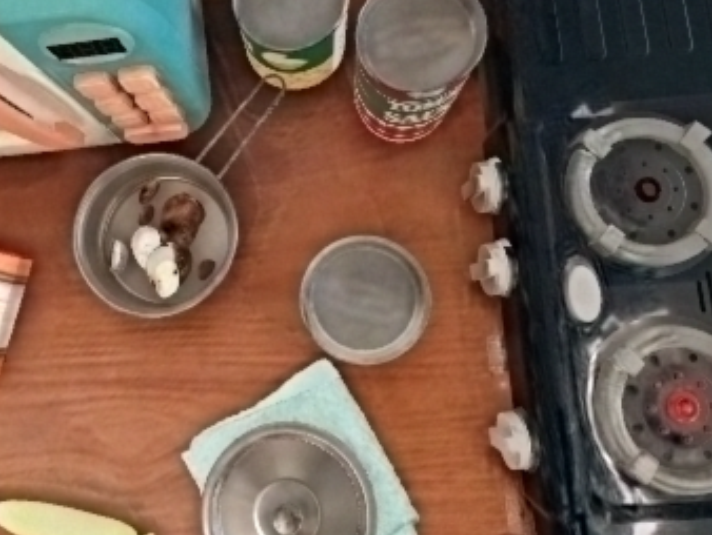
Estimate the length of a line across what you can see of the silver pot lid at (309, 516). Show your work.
Actual span ≈ 10.0 cm
Edges: (200, 516), (376, 516)
Apparent span = 376 - 200 = 176 px
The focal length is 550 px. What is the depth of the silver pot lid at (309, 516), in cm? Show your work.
Depth = focal length · actual span / apparent span = 550 · 10.0 / 176 = 31.2 cm
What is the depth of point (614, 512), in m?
0.273
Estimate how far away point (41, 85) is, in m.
0.264
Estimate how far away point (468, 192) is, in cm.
32.5
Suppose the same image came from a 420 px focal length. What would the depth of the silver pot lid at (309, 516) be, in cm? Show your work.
Depth = focal length · actual span / apparent span = 420 · 10.0 / 176 = 23.9 cm
